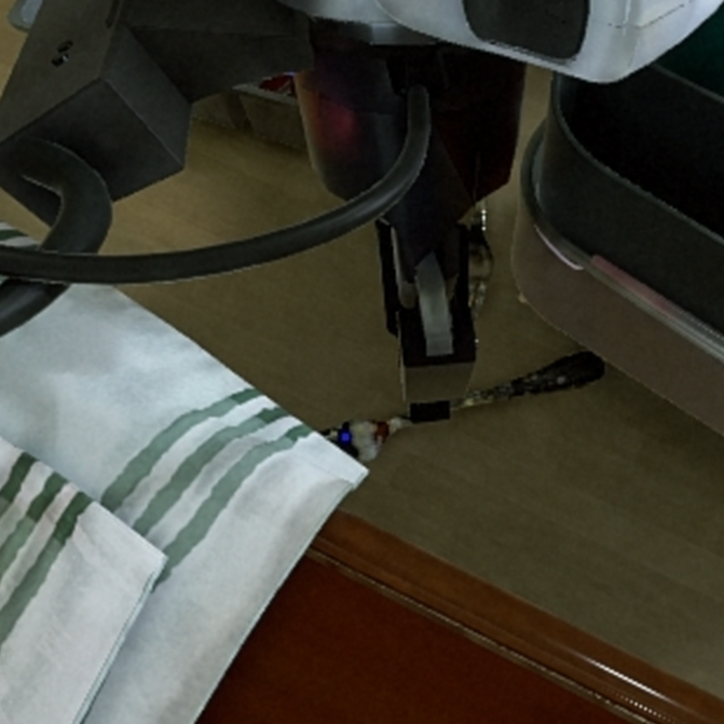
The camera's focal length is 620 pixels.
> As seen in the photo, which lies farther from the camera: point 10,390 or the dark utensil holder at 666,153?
the dark utensil holder at 666,153
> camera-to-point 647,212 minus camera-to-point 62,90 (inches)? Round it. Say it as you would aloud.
two inches
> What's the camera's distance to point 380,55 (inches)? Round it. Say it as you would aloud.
seven inches
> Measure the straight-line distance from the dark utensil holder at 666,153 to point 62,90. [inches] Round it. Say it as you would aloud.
eight inches
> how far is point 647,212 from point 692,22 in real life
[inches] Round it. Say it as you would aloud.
three inches
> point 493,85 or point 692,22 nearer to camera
point 692,22
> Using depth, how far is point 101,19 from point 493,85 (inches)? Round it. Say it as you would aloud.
four inches
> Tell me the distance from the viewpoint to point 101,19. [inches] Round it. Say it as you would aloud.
seven inches
